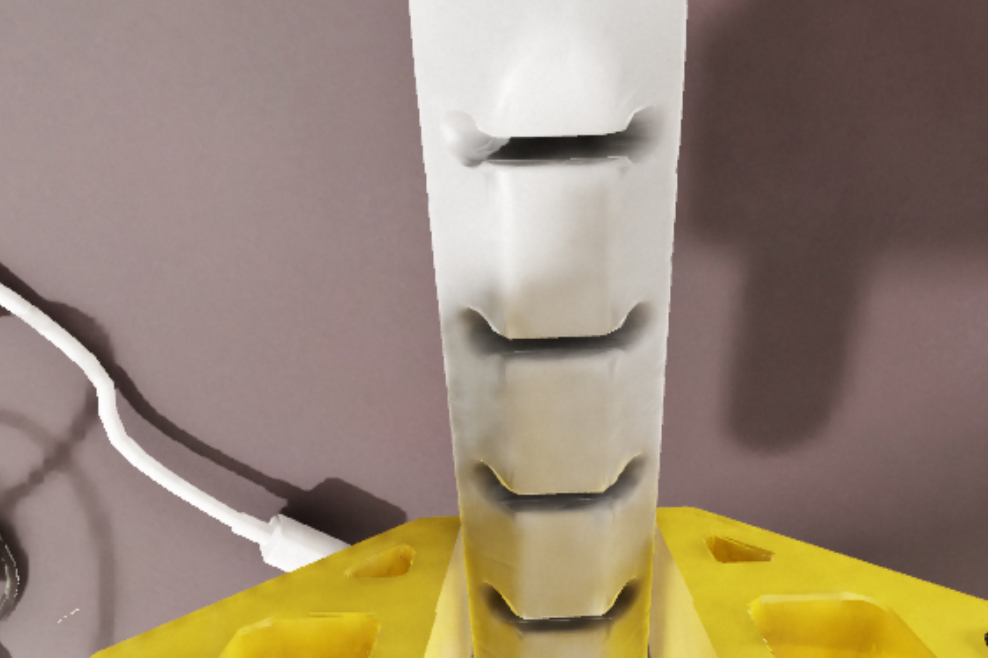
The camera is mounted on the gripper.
**Question:** Given the gripper's current pointing direction, how far ahead of the fingertips is the white cable @ (295, 543)? I need it in cm.
**Answer:** Around 5.2 cm forward.

**Question:** In which direction and by how much should the end effector translate sideways to align with the white cable @ (295, 543)? I need it in cm.
**Answer:** My estimate is 4.6 cm left.

